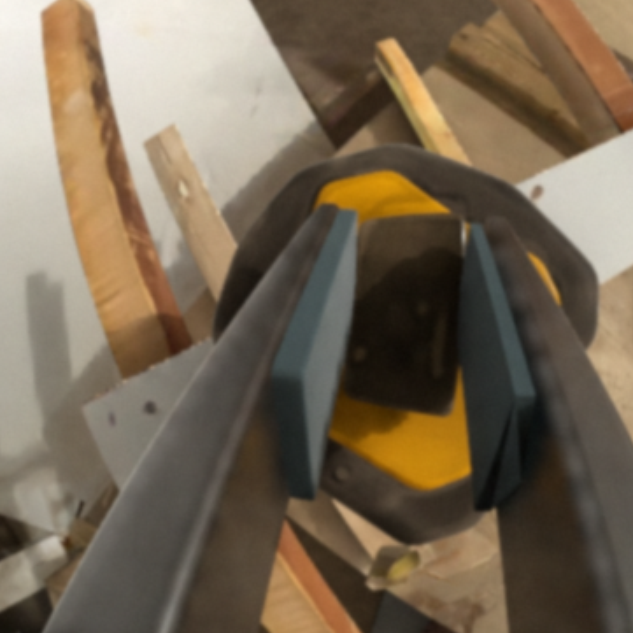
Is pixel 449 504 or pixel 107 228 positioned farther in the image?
pixel 107 228

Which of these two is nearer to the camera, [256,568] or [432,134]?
[256,568]

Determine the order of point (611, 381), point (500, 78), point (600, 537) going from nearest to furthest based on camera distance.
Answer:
point (600, 537)
point (611, 381)
point (500, 78)

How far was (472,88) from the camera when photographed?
45.7 centimetres

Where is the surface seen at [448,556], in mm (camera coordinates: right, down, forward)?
(123, 246, 400)

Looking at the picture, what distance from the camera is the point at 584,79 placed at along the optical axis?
0.15 meters

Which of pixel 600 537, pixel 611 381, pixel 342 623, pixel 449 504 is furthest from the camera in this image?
pixel 611 381

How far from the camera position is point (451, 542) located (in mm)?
401

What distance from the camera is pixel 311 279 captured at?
0.179 feet

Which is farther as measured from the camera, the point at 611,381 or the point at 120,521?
the point at 611,381

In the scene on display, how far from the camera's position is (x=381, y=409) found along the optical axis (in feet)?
0.28

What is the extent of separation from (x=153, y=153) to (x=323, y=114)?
923 mm

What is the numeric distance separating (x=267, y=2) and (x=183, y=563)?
170.5 centimetres

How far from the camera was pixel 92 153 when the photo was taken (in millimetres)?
186

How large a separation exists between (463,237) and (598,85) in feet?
0.47

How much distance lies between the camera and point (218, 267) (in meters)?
0.41

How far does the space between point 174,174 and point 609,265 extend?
1.340 feet

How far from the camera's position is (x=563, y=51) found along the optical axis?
15.5 cm

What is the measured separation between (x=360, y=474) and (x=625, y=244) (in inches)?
4.82

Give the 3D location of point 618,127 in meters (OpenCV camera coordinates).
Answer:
(0.125, -0.079, 0.147)

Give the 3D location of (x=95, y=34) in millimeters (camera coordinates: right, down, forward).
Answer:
(-143, -165, 217)

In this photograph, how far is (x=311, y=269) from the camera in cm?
5.7
